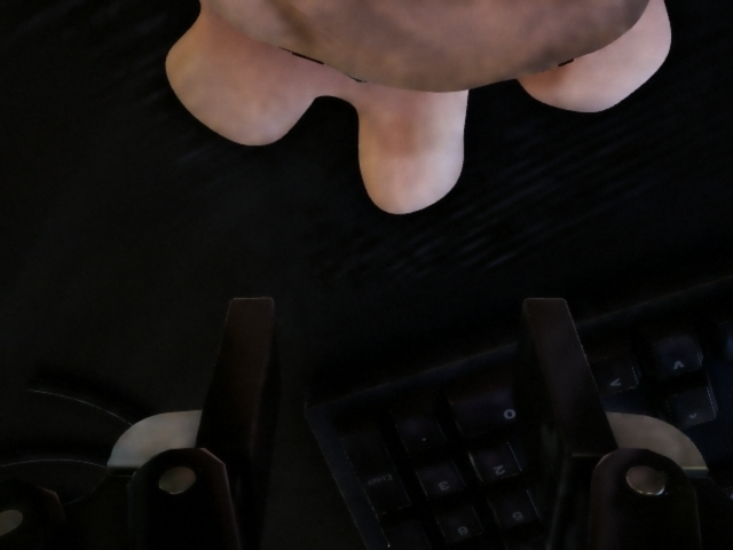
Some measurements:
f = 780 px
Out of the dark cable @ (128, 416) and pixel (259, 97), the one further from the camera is the dark cable @ (128, 416).
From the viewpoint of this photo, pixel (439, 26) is 144 mm away.
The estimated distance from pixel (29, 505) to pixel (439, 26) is 105 mm.
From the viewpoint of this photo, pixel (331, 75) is 211 mm away.
